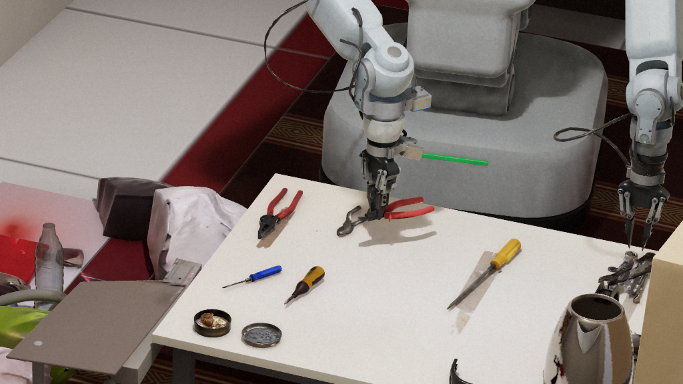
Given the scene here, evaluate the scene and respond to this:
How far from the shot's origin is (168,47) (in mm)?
5924

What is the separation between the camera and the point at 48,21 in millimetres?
5990

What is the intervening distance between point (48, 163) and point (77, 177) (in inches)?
3.58

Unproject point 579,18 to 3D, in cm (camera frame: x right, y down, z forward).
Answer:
(61.8, -45.1, 619.8)

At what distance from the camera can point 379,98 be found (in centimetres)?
430.1

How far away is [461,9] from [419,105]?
446mm

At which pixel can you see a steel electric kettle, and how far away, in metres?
(583, 327), 3.957 metres

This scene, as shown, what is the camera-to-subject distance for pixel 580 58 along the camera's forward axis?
5.268m

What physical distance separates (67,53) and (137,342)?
1825mm

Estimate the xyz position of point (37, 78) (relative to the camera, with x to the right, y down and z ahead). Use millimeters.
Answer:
(-730, -273, 5735)

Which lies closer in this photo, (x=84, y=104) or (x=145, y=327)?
(x=145, y=327)

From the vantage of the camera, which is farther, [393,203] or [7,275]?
[7,275]

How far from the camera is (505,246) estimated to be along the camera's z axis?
4.444m

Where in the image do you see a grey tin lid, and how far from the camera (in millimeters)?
(253, 331), 4177 millimeters

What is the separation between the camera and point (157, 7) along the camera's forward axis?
20.107ft

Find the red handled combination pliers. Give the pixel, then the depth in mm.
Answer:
(266, 225), 4492 mm

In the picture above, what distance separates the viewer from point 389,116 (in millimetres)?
4289

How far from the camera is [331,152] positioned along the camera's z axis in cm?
503.2

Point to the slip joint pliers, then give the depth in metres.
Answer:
[347,229], 4.490 metres

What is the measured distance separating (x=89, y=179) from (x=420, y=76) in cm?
85.7

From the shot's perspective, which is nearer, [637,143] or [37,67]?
[637,143]
